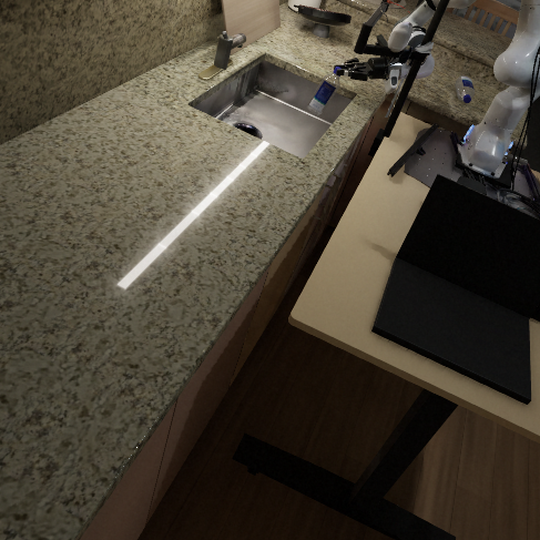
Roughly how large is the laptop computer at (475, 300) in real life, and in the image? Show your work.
Physical size ≈ 39.8 cm
Edge pixels: (446, 366), (516, 209)
Size in the image = √((516 − 446)² + (366 − 209)²) = 172 px
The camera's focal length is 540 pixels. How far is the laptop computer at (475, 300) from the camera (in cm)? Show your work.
Distance = focal length × physical size / size in the image = 540 × 39.8 / 172 = 125.0 cm
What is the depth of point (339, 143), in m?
1.652
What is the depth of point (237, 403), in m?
1.824
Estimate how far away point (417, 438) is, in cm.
131.0
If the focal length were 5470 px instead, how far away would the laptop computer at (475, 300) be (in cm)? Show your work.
Distance = focal length × physical size / size in the image = 5470 × 39.8 / 172 = 1265.7 cm
